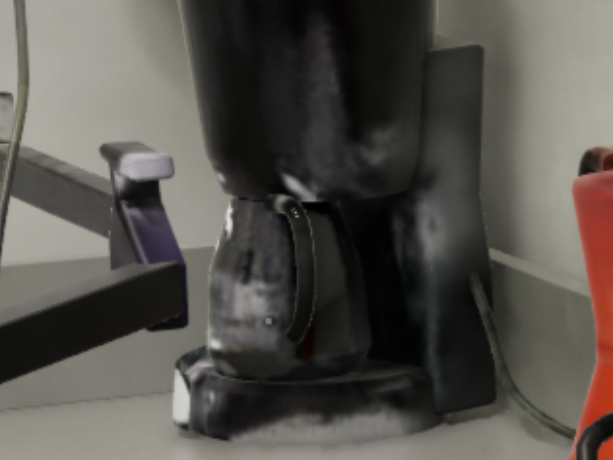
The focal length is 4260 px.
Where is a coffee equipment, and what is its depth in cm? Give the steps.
Position in the image: (268, 266)
Edge pixels: (290, 196), (290, 381)
Size in pixels = 381 − 196 = 185 px
Actual size ≈ 12.8 cm
Distance from the camera = focal length × actual size ÷ size in pixels = 4260 × 12.8 ÷ 185 = 294.7 cm
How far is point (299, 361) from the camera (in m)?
2.82
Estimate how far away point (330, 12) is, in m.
2.76
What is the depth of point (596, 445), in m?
2.16
